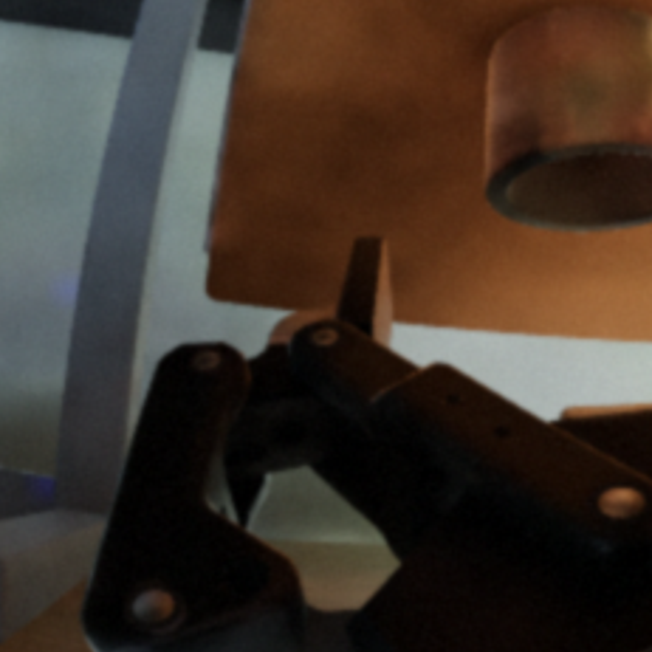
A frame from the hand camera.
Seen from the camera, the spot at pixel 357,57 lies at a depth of 0.209 m.
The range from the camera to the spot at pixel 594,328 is 0.542 m.
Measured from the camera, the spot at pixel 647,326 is 0.529 m away.
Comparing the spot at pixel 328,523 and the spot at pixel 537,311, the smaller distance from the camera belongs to the spot at pixel 537,311.
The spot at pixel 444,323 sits 0.543 m from the camera.
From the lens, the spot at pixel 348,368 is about 0.110 m away.
